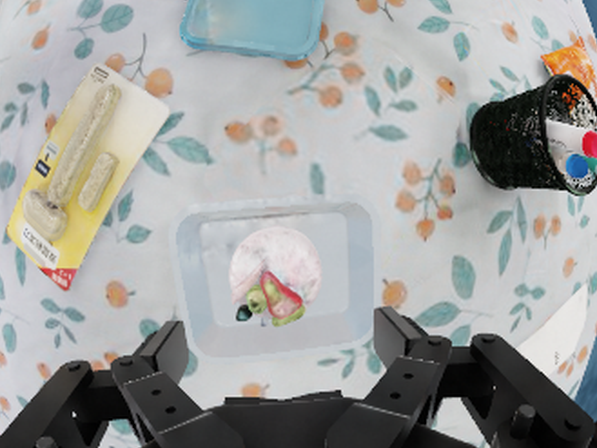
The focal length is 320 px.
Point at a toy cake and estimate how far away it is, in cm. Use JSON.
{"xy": [262, 282], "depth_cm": 21.4}
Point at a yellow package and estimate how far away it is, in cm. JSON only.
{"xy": [62, 222], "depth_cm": 23.8}
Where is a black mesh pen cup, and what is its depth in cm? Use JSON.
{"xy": [516, 171], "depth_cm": 19.9}
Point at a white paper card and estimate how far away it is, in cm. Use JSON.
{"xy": [561, 343], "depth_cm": 27.4}
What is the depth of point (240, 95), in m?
0.24
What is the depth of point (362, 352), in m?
0.27
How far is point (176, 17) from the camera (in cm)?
22.7
